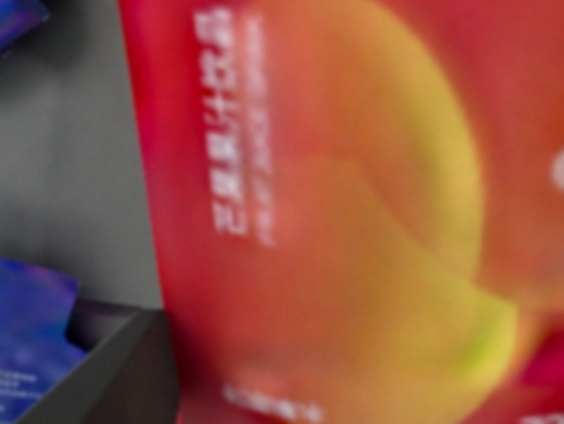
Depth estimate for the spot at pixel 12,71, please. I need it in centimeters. 22.0
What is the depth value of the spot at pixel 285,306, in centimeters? 8.9
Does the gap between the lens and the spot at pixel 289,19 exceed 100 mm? no
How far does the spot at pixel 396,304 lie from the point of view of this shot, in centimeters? 8.4
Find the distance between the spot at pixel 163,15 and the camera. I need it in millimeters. 79
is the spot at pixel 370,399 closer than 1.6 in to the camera no
